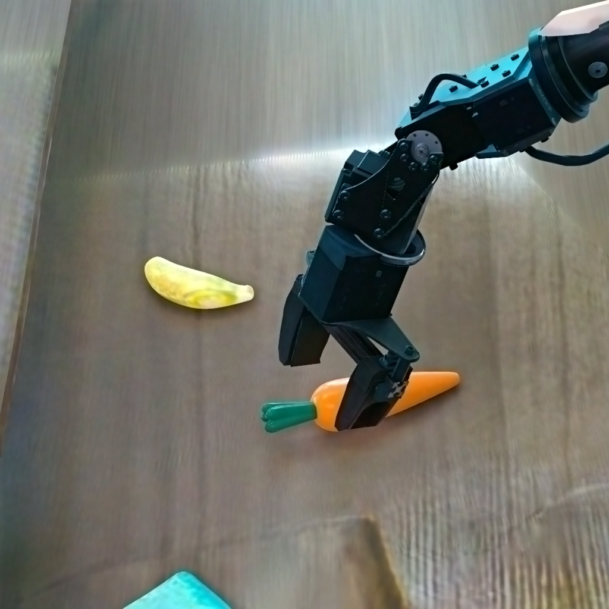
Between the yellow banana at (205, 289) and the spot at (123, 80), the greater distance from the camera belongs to the spot at (123, 80).
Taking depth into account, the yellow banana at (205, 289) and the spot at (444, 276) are fifteen centimetres apart.
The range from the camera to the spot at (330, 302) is ninety-seven centimetres.
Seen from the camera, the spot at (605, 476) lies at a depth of one hundred six centimetres.
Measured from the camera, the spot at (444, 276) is one hundred eighteen centimetres away.
